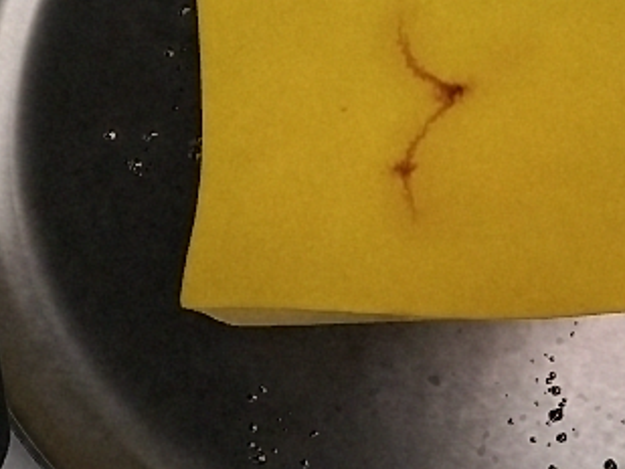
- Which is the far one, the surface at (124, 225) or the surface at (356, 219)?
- The surface at (124, 225)
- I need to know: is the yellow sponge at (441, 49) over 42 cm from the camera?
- No
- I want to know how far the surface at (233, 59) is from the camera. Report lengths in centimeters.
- Roughly 19.5 cm
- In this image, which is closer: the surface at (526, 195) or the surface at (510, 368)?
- The surface at (526, 195)
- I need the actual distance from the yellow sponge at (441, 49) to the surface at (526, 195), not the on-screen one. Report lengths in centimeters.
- Roughly 3.5 cm
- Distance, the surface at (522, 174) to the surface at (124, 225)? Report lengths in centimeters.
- Roughly 11.9 cm
